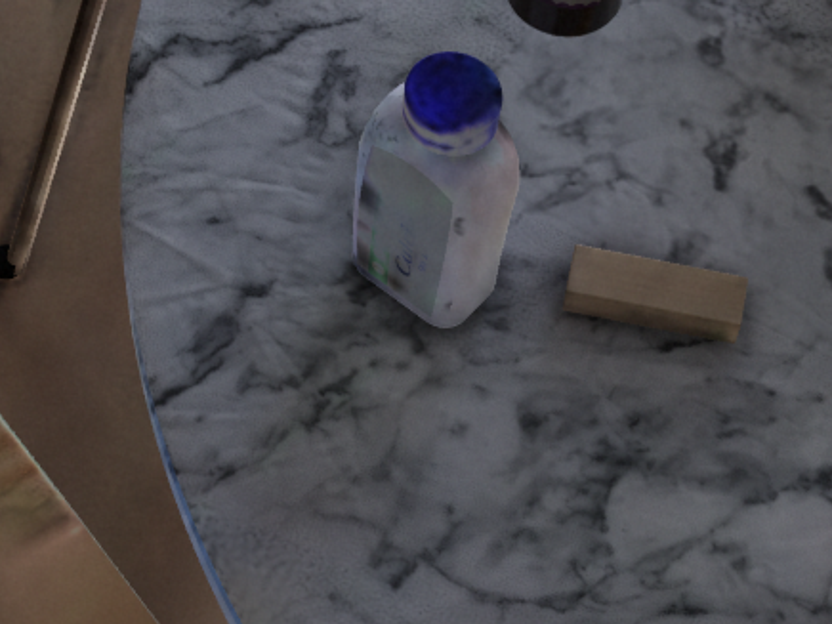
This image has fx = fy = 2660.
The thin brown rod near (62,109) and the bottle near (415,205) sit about eighty-six centimetres from each other.
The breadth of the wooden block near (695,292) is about three centimetres.
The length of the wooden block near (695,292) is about seven centimetres.
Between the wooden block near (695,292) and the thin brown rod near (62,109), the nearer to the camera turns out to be the wooden block.
